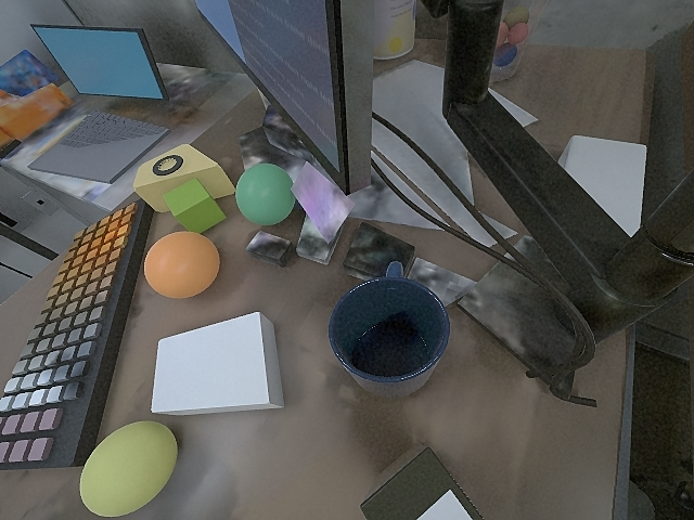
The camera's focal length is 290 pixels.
[request] Is the distance from the camera to the point at (538, 79) greater than the distance to the dark blue mug at pixel (380, 339)? Return JSON.
[reply] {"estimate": true}
[request] what depth is the yellow green ball at pixel (144, 469) at
Report lengths in inches. Return JSON.
[reply] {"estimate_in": 8.8}
[request] How far back is the pale yellow block at pixel (169, 170) relative to the white box at pixel (252, 380), as seen by the camera (inches)? Return JSON.
[reply] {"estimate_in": 6.0}
[request] Depth reading at the point at (309, 194) (inches)? Return JSON.
[reply] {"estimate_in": 12.0}
